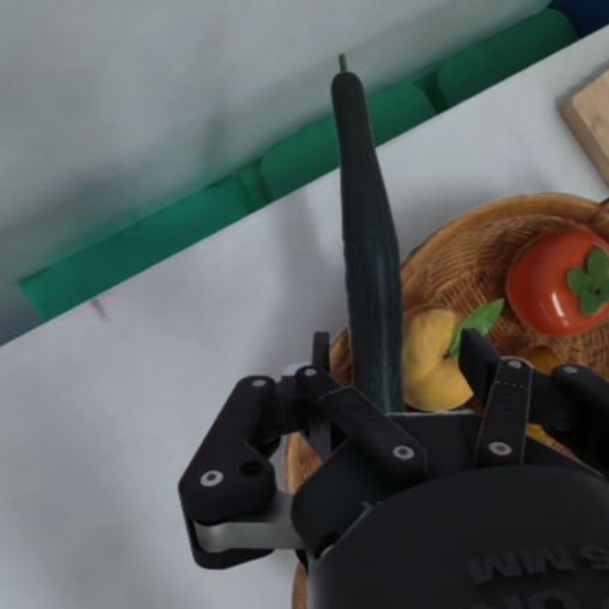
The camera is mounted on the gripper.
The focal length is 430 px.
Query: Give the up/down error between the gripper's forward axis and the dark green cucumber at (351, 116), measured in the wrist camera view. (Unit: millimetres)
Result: 104 mm up
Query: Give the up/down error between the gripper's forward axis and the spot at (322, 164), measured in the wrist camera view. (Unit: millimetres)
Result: 65 mm up
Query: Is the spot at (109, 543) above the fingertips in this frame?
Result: no
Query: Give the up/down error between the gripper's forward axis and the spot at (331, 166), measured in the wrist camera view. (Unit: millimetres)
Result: 63 mm up
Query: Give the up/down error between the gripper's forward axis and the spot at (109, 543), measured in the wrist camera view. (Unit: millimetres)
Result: 179 mm down
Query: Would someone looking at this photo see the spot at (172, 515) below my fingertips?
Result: yes
